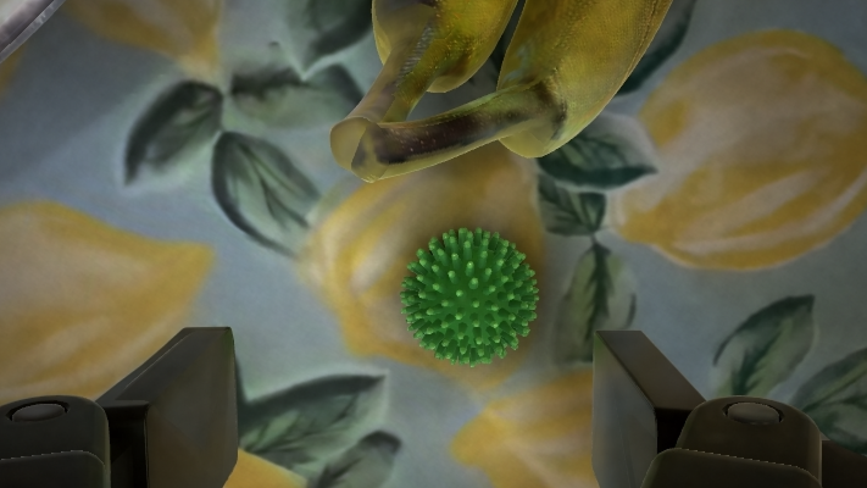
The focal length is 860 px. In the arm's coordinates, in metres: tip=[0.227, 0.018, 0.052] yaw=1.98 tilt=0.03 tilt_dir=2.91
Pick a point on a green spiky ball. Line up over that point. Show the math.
Green spiky ball: pixel (488, 281)
Where the gripper would land: (420, 281)
Gap right in the image ≈ 0.018 m
Gap up in the image ≈ 0.001 m
Image right, in the arm's axes = (cos(yaw), sin(yaw)) = (cos(1.98), sin(1.98)) = (-0.398, 0.917)
Image up, in the arm's axes = (-sin(yaw), cos(yaw)) = (-0.917, -0.398)
Move = gap right × image right + gap up × image up = 0.018 × (-0.398, 0.917) + 0.001 × (-0.917, -0.398) = (-0.008, 0.016) m
Target = tip + move = (0.227, 0.018) + (-0.008, 0.016) = (0.219, 0.034) m
Distance to move = √((-0.008)² + 0.016²) = 0.018 m
Already lined up (within 0.02 m)? 0.018 < 0.02, so yes
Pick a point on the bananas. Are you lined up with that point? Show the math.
Bananas: pixel (461, 29)
Where the gripper would land: (420, 281)
Gap right in the image ≈ 0.010 m
Gap up in the image ≈ 0.062 m
Image right, in the arm's axes = (cos(yaw), sin(yaw)) = (cos(1.98), sin(1.98)) = (-0.398, 0.917)
Image up, in the arm's axes = (-sin(yaw), cos(yaw)) = (-0.917, -0.398)
Move = gap right × image right + gap up × image up = 0.010 × (-0.398, 0.917) + 0.062 × (-0.917, -0.398) = (-0.061, -0.016) m
Target = tip + move = (0.227, 0.018) + (-0.061, -0.016) = (0.166, 0.002) m
Distance to move = √((-0.061)² + (-0.016)²) = 0.063 m
Lined up (within 0.02 m)? 0.063 ≥ 0.02, so no
